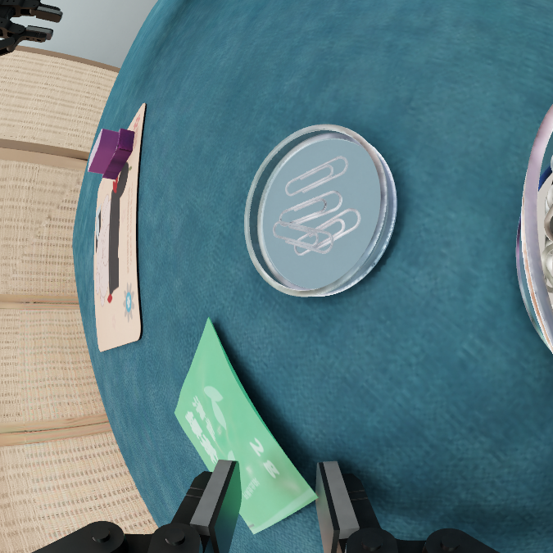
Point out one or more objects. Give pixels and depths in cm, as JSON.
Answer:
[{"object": "purple block", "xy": [111, 154], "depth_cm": 26.1}, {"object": "green sachet", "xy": [274, 491], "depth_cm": 9.7}, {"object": "paper clip", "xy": [307, 187], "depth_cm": 10.0}]

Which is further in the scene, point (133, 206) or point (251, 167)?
point (133, 206)

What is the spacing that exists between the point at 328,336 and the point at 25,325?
1.008m

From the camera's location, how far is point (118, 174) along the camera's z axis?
298mm

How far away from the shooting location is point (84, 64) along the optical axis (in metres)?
0.716

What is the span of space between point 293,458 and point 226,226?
0.109 m

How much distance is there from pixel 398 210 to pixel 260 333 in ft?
0.239

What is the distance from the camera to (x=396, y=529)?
0.225 feet

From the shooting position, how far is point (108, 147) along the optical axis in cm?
25.2

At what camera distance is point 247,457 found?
0.110 metres

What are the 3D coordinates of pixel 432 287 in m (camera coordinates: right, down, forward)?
(0.043, 0.003, 0.072)

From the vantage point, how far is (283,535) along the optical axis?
10.5 centimetres

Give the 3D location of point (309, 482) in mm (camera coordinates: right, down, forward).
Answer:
(13, 84, 97)

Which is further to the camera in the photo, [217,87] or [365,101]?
[217,87]

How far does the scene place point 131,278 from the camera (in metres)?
0.232

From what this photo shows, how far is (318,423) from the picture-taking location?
0.096m

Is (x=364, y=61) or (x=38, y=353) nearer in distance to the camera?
(x=364, y=61)

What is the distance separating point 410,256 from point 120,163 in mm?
319
